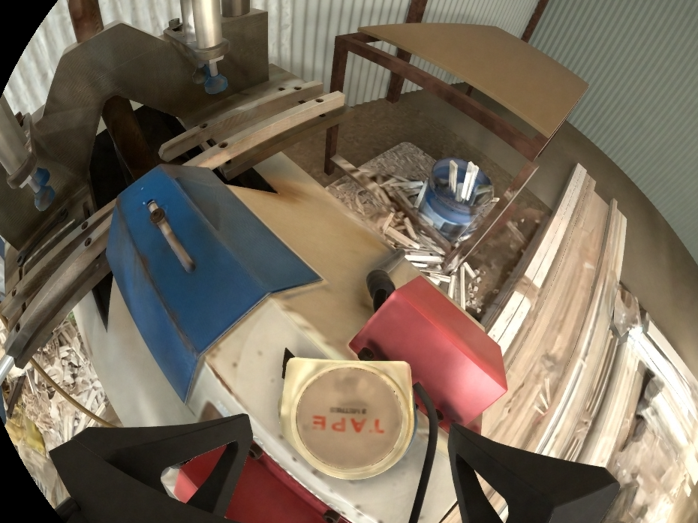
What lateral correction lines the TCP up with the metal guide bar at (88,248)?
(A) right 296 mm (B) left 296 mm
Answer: (B)
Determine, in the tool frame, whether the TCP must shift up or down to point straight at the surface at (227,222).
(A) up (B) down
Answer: (A)
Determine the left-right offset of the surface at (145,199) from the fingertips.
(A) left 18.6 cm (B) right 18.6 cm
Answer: (A)
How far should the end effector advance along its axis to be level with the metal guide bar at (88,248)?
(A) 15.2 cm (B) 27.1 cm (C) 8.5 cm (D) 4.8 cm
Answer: (C)
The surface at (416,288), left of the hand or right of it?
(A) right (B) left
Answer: (A)
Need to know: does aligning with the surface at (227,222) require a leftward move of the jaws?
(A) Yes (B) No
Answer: (A)
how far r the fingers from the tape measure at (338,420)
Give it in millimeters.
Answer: 9 mm
